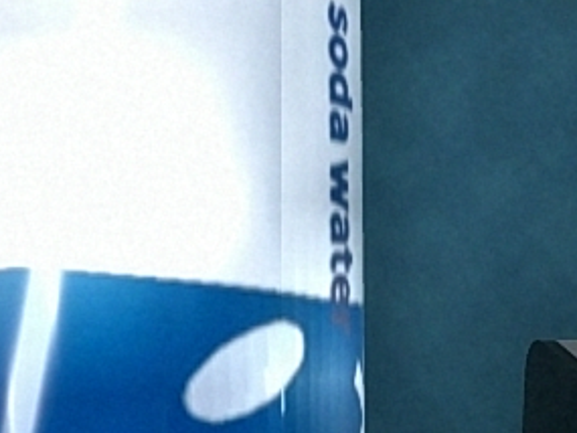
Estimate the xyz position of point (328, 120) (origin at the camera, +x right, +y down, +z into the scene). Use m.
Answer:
(0.004, -0.010, 0.136)

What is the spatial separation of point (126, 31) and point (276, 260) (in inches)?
1.07

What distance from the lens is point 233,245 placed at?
125 mm

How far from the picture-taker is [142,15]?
0.122 metres

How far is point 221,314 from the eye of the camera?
12.4 centimetres

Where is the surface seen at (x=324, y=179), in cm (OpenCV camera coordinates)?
(0.4, -0.4, 13.5)

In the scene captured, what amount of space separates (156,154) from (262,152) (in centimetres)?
1.2

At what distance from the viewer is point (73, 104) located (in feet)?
0.394

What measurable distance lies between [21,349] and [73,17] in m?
0.032

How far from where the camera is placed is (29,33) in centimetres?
12.0

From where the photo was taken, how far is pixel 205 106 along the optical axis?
12.4 centimetres

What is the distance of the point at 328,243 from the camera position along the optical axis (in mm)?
135

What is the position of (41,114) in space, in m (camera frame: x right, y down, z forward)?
(-0.024, -0.010, 0.120)

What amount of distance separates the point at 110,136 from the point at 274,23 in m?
0.022

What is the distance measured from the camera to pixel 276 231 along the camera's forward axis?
0.421 feet

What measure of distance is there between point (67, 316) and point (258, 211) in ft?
0.072

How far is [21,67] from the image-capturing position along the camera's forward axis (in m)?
0.120

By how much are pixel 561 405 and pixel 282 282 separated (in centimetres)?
3.0
